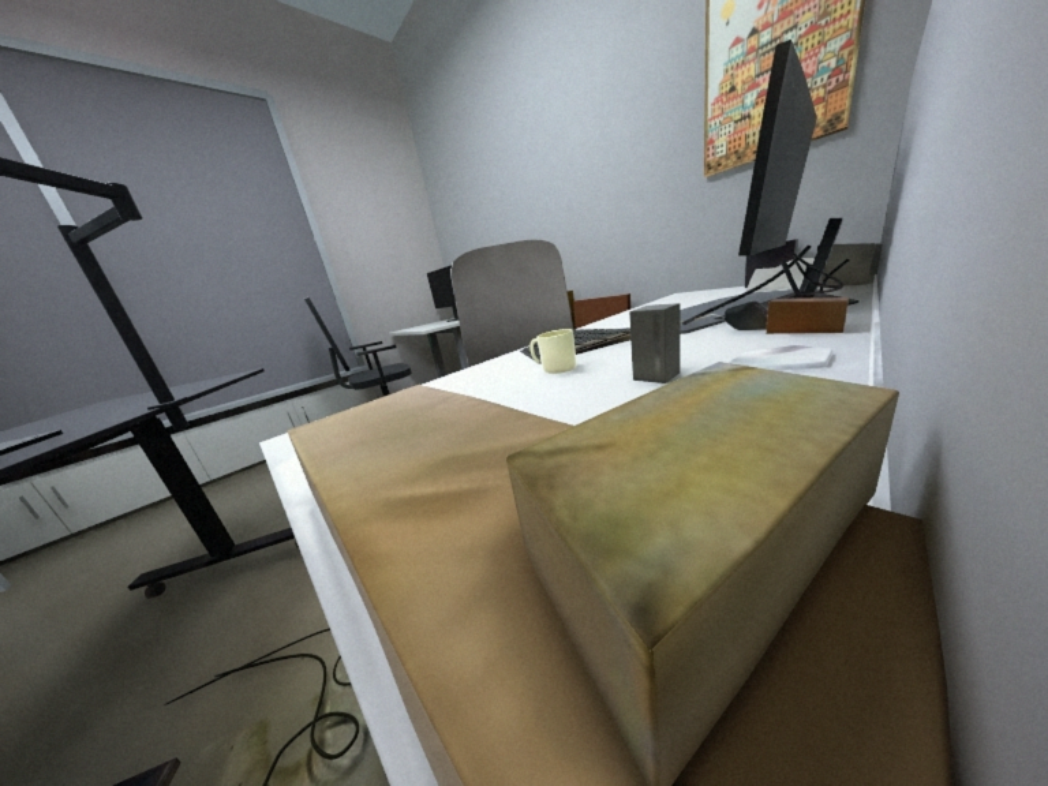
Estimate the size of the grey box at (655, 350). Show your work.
Real span ≈ 12.4 cm
Edges: (655, 304), (655, 381)
Apparent span = 381 − 304 = 77 px
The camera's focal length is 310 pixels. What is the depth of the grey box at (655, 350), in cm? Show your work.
Distance = focal length × real span / apparent span = 310 × 12.4 / 77 = 49.9 cm
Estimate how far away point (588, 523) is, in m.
0.08
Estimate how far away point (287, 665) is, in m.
0.92
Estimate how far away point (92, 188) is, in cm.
59.3
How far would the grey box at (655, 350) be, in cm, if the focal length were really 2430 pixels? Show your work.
Distance = focal length × real span / apparent span = 2430 × 12.4 / 77 = 391.3 cm
